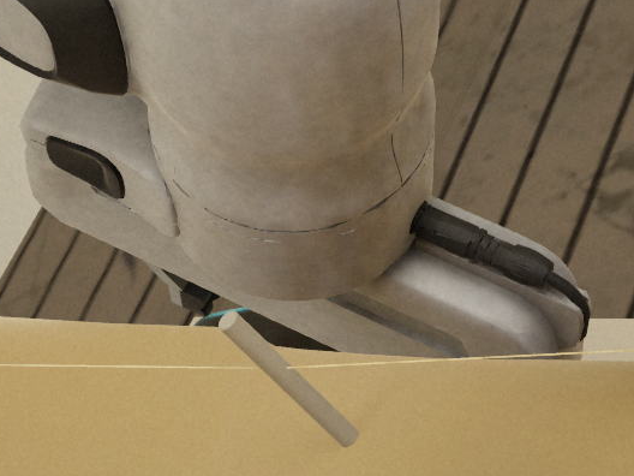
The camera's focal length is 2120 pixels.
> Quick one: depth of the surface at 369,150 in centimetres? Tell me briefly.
The depth of the surface at 369,150 is 60.9 centimetres.
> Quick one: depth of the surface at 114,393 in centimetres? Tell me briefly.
The depth of the surface at 114,393 is 50.2 centimetres.
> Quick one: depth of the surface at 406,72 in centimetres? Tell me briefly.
The depth of the surface at 406,72 is 58.1 centimetres.
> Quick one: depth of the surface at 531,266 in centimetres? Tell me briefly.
The depth of the surface at 531,266 is 65.3 centimetres.
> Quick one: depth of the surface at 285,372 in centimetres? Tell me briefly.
The depth of the surface at 285,372 is 41.6 centimetres.
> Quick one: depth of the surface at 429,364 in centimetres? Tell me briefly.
The depth of the surface at 429,364 is 44.0 centimetres.
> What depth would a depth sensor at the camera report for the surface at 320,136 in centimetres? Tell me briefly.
The z-distance from the camera to the surface at 320,136 is 58.1 centimetres.
